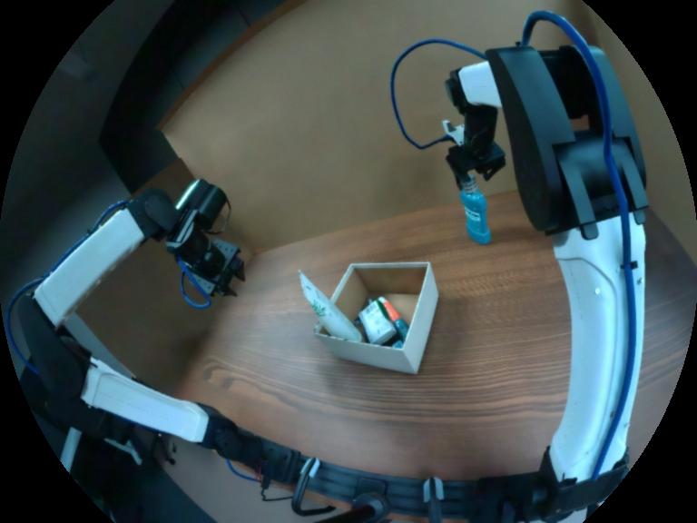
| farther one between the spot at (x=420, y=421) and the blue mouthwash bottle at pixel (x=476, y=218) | the blue mouthwash bottle at pixel (x=476, y=218) |
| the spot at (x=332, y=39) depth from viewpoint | 45.0 centimetres |
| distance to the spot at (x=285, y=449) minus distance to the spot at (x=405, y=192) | -41.0 centimetres |
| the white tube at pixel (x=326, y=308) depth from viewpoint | 38.8 centimetres |
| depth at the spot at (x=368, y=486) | 24.6 centimetres |
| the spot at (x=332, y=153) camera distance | 70.4 centimetres |
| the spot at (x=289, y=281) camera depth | 80.5 centimetres |
